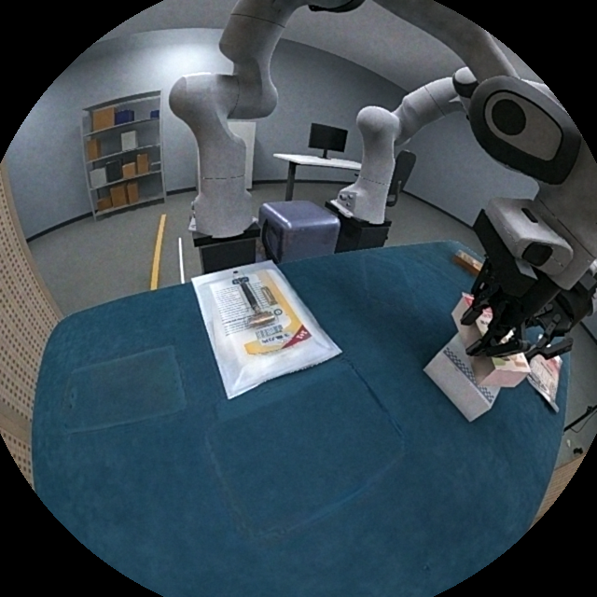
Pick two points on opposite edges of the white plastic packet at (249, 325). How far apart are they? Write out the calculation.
True size ~ 16.2 cm
Edge pixels: (209, 338), (307, 308)
Apparent size = sqrt((307 - 209)**2 + (338 - 308)**2) = 102 px
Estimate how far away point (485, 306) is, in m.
0.24
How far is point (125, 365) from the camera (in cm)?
24.2
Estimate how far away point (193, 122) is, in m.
0.32
